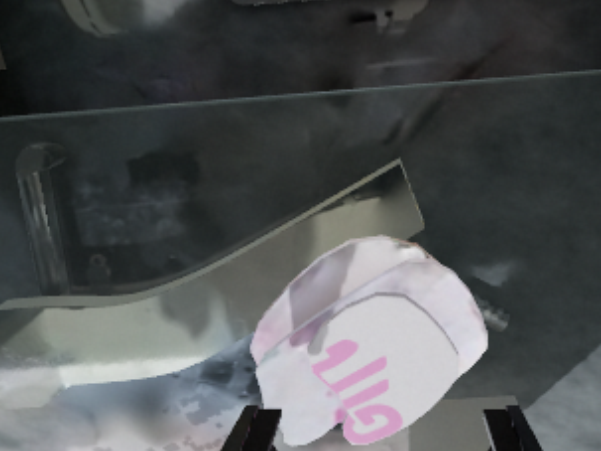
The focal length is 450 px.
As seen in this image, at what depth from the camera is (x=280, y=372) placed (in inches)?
7.44

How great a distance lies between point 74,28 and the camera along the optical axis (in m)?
0.945

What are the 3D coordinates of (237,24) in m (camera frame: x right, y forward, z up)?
(-0.111, 0.870, 0.412)

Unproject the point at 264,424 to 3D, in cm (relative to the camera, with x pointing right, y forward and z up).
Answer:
(-0.6, 15.9, -5.7)

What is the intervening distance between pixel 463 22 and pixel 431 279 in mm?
790

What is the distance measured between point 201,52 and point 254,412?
87.2cm

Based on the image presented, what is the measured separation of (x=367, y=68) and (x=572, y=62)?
1.353 feet

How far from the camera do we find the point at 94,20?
0.930 metres

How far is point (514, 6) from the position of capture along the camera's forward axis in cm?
73.5

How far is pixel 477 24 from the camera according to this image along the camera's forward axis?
0.765m

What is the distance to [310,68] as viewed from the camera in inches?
34.38

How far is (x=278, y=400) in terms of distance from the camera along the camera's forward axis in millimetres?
194

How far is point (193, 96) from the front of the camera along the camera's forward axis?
950 mm

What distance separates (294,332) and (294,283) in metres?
0.019

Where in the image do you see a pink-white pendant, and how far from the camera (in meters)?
[447,300], 0.163 meters
